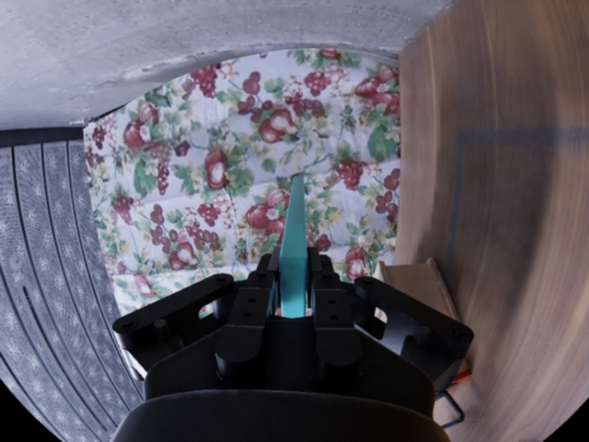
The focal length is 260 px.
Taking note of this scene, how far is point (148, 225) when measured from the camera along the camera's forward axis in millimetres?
658

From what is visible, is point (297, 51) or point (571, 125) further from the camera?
point (297, 51)

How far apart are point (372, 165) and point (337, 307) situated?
0.578 meters

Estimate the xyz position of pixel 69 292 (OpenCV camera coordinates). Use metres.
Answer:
(-1.276, 0.406, 1.075)

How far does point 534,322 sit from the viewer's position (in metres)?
0.184

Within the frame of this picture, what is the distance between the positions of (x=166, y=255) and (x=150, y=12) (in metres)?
0.602

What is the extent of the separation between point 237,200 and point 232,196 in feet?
0.054

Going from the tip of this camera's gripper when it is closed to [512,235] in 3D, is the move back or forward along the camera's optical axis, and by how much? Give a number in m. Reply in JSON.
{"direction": "forward", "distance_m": 0.078}

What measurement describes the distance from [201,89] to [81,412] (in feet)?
5.981

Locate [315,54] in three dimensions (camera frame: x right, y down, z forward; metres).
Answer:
(0.048, -0.377, 0.517)

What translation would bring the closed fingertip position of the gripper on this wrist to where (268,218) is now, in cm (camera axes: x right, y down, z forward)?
(-6.5, -3.4, 50.3)

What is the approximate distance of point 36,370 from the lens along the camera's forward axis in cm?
69.8

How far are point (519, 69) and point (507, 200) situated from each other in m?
0.158

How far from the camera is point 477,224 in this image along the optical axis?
0.310 meters

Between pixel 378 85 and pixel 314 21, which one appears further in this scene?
pixel 378 85

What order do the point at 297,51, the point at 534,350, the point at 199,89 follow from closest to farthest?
1. the point at 534,350
2. the point at 297,51
3. the point at 199,89

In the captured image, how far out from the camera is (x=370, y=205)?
66.4cm

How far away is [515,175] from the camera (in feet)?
0.743

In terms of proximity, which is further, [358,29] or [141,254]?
[141,254]

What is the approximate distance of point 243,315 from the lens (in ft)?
0.263

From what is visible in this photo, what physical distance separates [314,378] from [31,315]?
1.519 m

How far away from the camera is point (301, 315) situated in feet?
0.436

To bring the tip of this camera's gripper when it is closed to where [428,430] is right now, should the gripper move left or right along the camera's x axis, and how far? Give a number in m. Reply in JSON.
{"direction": "right", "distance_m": 0.020}

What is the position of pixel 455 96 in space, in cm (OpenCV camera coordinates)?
(25.4, -19.7, 33.2)

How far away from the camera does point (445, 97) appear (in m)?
0.360

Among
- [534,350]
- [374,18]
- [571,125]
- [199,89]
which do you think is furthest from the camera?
[199,89]

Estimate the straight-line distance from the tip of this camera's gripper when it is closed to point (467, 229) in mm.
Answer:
313
